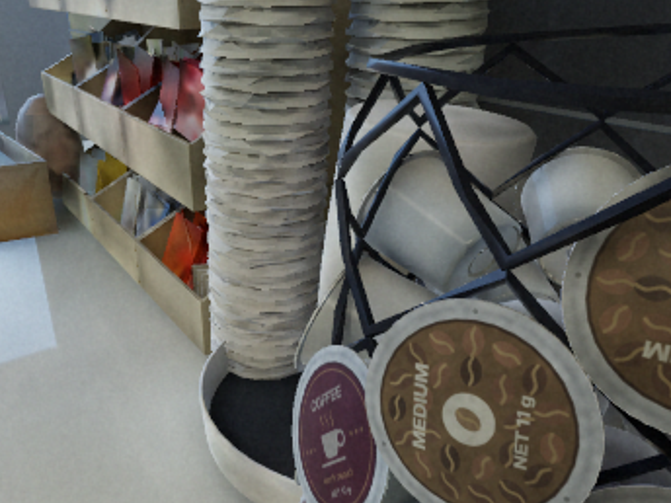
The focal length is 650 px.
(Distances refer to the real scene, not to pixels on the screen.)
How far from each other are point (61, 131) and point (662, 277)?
0.859 metres

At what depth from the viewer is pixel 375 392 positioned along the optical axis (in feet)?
0.491

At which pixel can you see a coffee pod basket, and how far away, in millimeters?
[437, 207], 233 millimeters

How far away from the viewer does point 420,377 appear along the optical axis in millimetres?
142

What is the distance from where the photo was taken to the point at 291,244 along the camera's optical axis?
1.459ft

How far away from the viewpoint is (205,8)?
402 millimetres

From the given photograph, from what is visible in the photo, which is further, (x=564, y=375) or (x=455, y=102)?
(x=455, y=102)

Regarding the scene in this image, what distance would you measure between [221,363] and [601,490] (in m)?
0.374

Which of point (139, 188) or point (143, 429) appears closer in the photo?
point (143, 429)

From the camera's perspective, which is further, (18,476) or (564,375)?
(18,476)

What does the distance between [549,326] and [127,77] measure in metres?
0.588

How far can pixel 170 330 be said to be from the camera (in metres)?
0.580

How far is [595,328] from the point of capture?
0.127 meters

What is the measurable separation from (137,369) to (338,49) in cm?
30.5

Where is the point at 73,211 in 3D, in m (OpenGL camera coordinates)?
(-0.362, 0.055, -0.858)

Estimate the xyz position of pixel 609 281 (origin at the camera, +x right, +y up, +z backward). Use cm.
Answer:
(5.0, -0.6, -12.6)

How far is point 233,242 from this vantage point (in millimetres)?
443

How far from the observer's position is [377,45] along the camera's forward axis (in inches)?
15.85
